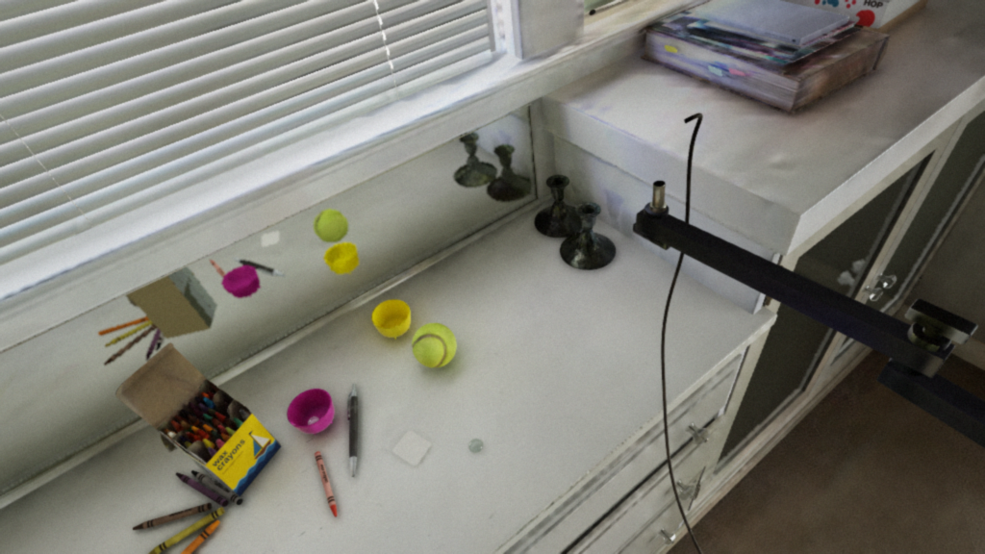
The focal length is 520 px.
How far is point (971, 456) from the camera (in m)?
1.393
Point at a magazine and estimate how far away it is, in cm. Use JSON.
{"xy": [752, 35], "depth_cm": 76.2}
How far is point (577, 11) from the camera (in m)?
0.799
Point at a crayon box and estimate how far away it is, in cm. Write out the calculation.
Location: (174, 374)
Endpoints: (137, 369), (258, 473)
Span in pixels = √((258 − 137)² + (473 − 369)²) = 160 px
Physical span ≈ 19.6 cm
Depth = focal length × physical span / span in pixels = 520 × 19.6 / 160 = 63.7 cm
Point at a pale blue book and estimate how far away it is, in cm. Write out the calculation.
Location: (801, 20)
Endpoints: (709, 4), (828, 31)
Span in pixels = √((828 − 709)² + (31 − 4)²) = 122 px
Physical span ≈ 18.7 cm
Depth = focal length × physical span / span in pixels = 520 × 18.7 / 122 = 79.7 cm
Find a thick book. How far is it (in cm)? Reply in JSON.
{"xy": [759, 77], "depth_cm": 74.0}
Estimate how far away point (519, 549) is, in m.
0.658
